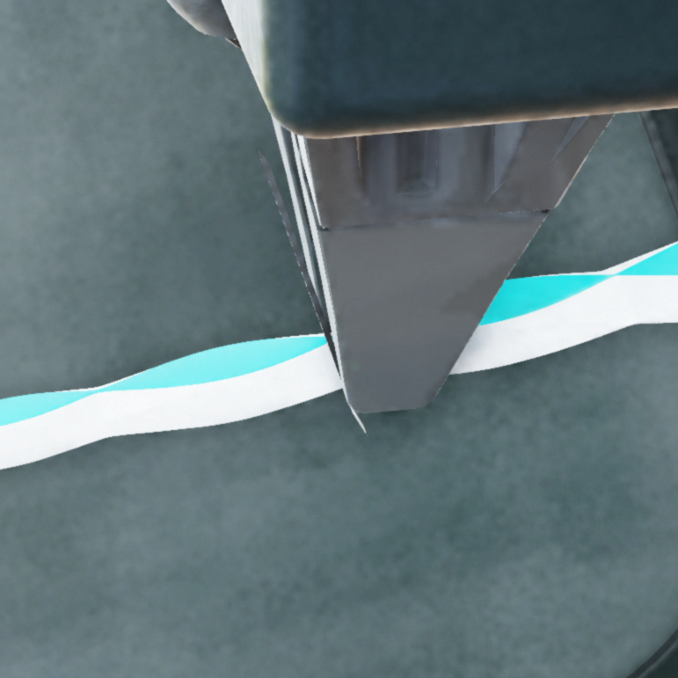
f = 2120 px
How far into the scene is the spot at pixel (428, 625), counting from the camera in inches? No need to be exact.
Answer: 12 inches
How much distance separates the camera from the spot at pixel (108, 611) in inches? No need to be exact.
Answer: 12 inches
Give an estimate of the distance between the spot at pixel (492, 266) and the spot at pixel (107, 237). [inches] No need to be exact.
Answer: 4 inches
Compared with the spot at pixel (359, 30), is the spot at pixel (107, 237) closer to the camera?
Answer: no
Guess how far the spot at pixel (25, 281) is from the lens. [inches] No need to be exact.
Answer: 13 inches
farther from camera: the spot at pixel (492, 266) or the spot at pixel (121, 296)?
Answer: the spot at pixel (121, 296)
